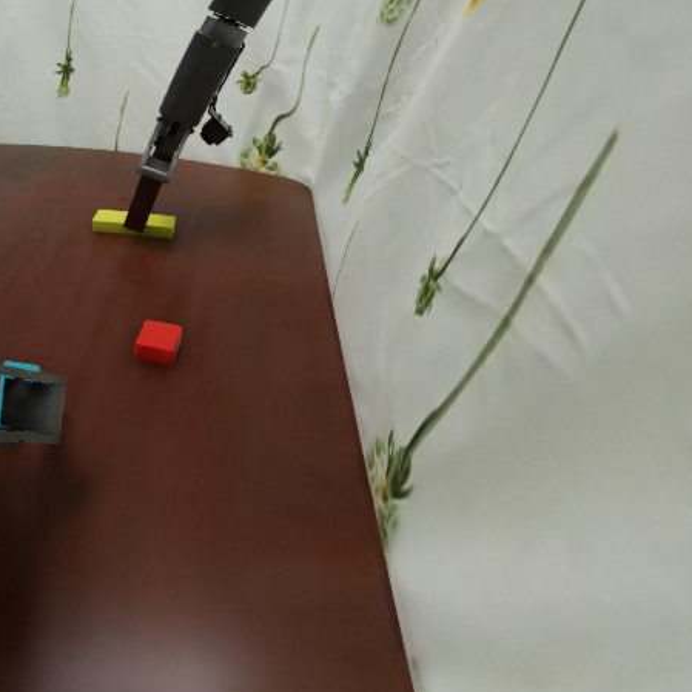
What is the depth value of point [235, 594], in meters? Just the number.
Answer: 0.215
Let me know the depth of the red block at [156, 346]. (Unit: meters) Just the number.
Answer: 0.317
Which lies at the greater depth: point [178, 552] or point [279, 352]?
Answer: point [279, 352]
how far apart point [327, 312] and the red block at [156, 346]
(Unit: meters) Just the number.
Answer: 0.176
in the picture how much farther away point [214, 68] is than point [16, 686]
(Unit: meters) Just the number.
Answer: 0.201
